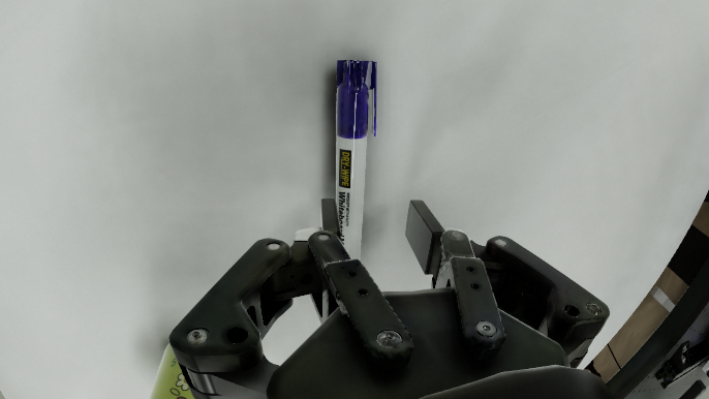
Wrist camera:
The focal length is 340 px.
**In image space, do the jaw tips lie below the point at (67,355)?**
no

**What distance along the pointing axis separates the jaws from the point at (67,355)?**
19 millimetres

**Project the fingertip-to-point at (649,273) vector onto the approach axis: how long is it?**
26 millimetres

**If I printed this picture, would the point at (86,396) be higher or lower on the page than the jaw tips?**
lower

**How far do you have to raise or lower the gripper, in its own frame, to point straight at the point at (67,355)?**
down 160 millimetres

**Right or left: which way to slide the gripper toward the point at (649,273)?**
right

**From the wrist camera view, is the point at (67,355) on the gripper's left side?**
yes

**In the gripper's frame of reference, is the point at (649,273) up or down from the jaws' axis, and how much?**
down 94 millimetres

